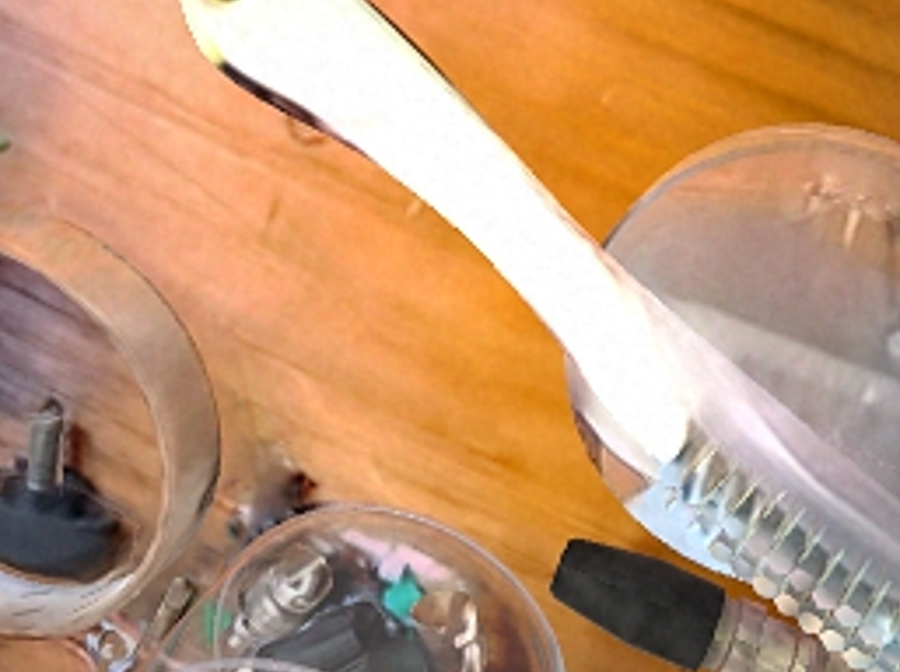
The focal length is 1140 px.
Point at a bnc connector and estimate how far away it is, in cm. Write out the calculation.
Position in the image: (607, 596)
Endpoints: (710, 670), (740, 598)
Size in pixels = √((740 - 710)² + (670 - 598)²) = 78 px
Real size ≈ 1.3 cm
Depth = focal length × real size / size in pixels = 1140 × 1.3 / 78 = 19.0 cm
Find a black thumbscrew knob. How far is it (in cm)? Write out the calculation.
Position in the image: (82, 540)
Endpoints: (8, 476), (115, 577)
Size in pixels = √((115 - 8)² + (577 - 476)²) = 147 px
Real size ≈ 3.0 cm
Depth = focal length × real size / size in pixels = 1140 × 3.0 / 147 = 23.3 cm
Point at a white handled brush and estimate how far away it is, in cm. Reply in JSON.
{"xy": [365, 61], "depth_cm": 17.5}
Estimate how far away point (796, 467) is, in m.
0.158
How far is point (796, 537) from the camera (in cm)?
15.3
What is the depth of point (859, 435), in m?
0.185
